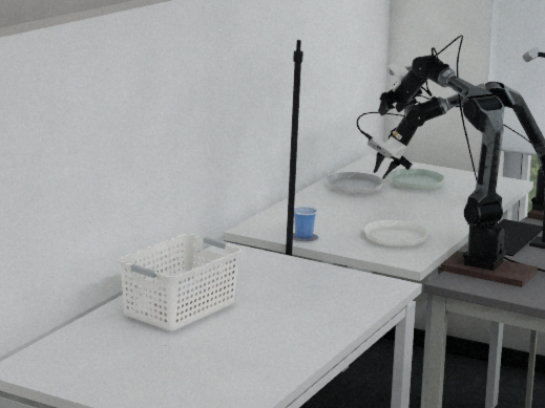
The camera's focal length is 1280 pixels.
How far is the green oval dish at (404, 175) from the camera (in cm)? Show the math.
True span ~ 19.0 cm
Opposite edges: (389, 179), (444, 179)
Span in pixels = 444 - 389 = 55 px
Depth = focal length * true span / span in pixels = 1280 * 19.0 / 55 = 442.2 cm
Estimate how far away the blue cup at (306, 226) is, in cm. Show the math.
True span ~ 9.6 cm
Opposite edges: (306, 206), (306, 239)
Span in pixels = 239 - 206 = 33 px
Depth = focal length * true span / span in pixels = 1280 * 9.6 / 33 = 372.4 cm
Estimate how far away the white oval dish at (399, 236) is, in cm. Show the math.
True span ~ 17.9 cm
Opposite edges: (365, 233), (428, 233)
Span in pixels = 428 - 365 = 63 px
Depth = focal length * true span / span in pixels = 1280 * 17.9 / 63 = 363.7 cm
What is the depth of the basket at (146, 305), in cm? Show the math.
True span ~ 29.1 cm
Opposite edges: (122, 303), (238, 260)
Span in pixels = sqrt((238 - 122)**2 + (303 - 260)**2) = 124 px
Depth = focal length * true span / span in pixels = 1280 * 29.1 / 124 = 300.4 cm
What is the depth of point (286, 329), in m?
2.986
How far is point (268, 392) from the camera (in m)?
2.666
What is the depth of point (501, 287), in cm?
341.2
